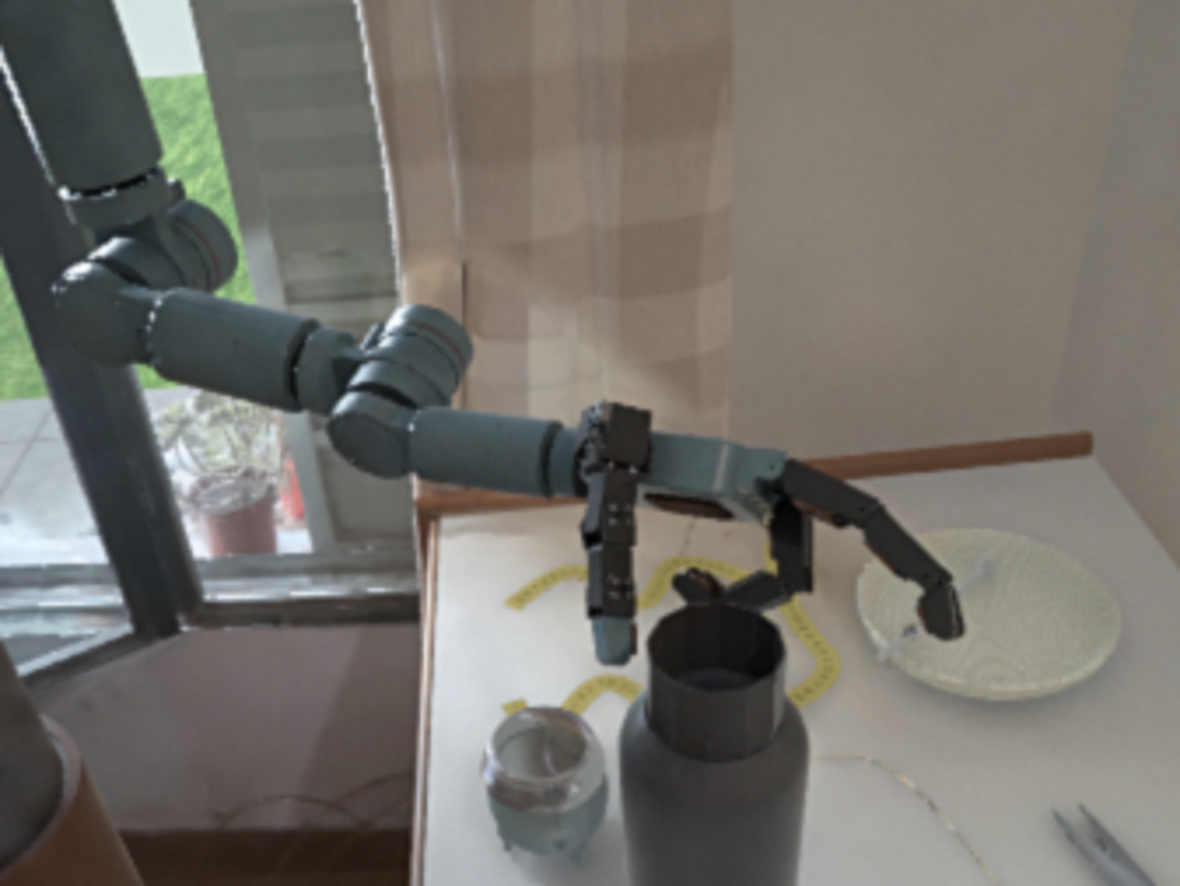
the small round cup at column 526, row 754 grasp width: 7.9cm.
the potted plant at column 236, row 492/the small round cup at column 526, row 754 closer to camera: The small round cup.
